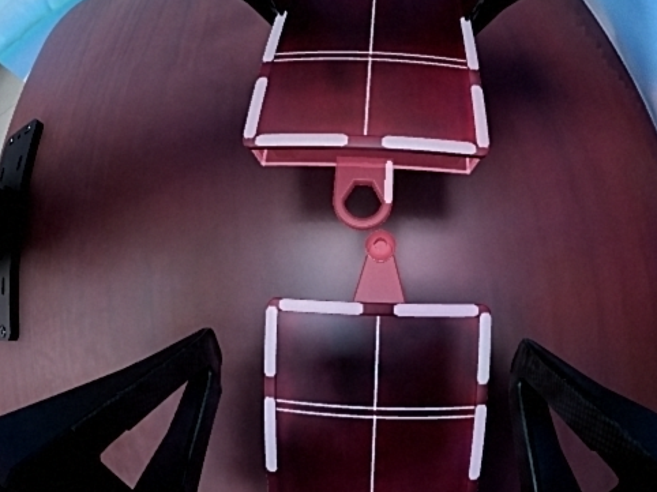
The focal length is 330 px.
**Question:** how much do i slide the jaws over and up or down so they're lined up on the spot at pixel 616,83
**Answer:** right 17.7 cm and up 9.8 cm

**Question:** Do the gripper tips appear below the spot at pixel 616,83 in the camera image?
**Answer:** yes

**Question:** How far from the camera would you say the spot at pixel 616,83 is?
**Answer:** roughly 17.4 cm

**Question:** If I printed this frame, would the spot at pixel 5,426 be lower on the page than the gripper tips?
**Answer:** yes

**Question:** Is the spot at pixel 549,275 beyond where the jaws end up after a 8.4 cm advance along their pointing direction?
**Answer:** no

